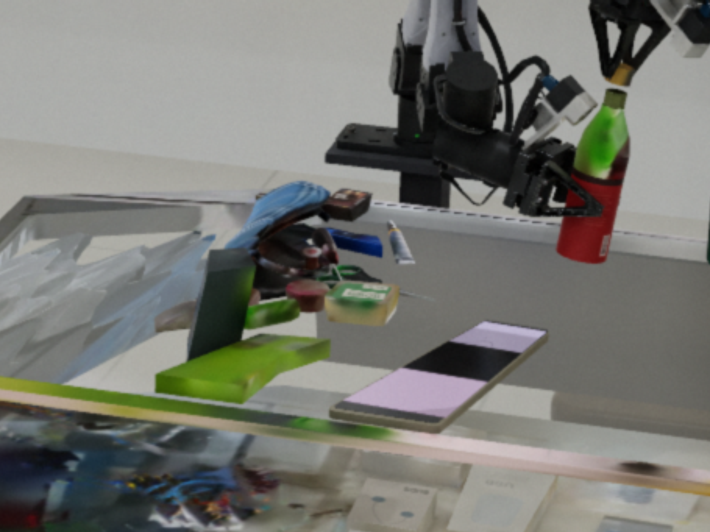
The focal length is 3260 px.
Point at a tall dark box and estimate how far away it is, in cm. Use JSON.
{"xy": [223, 328], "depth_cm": 324.1}
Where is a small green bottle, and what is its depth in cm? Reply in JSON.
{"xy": [283, 306], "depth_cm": 334.2}
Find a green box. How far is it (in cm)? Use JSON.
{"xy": [230, 375], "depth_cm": 317.4}
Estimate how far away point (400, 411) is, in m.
3.14
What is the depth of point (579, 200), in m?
3.51
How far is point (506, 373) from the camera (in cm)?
324.4
